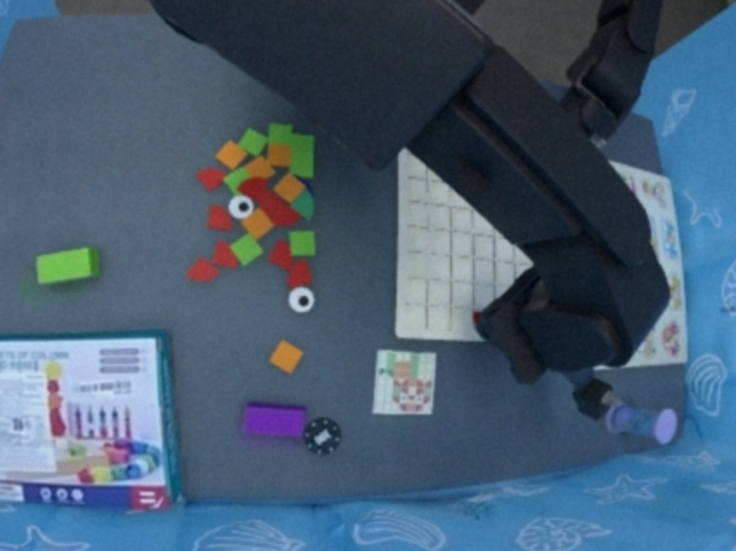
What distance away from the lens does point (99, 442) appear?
371mm

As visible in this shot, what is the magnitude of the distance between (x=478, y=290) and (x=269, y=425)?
10.83 inches

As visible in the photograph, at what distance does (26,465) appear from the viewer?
1.131 feet

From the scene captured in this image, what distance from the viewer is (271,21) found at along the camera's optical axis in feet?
0.59

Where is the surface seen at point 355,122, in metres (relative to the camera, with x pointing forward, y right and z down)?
(0.204, -0.004, -0.069)

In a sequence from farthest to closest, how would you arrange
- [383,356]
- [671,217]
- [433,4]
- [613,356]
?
[671,217] → [383,356] → [613,356] → [433,4]

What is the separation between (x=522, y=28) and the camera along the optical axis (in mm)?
1616

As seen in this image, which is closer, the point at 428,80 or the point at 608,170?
the point at 428,80

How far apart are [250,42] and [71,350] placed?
0.34 meters

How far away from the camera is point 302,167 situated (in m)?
0.49

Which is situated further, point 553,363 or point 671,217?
point 671,217

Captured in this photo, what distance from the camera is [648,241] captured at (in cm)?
25.0

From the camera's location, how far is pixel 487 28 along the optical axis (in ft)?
5.12

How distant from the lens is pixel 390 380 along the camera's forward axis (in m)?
0.48

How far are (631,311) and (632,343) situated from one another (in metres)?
0.02

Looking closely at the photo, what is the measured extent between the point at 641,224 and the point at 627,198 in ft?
0.06

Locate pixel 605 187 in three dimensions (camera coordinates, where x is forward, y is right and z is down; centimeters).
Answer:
(23.7, 13.4, -4.9)
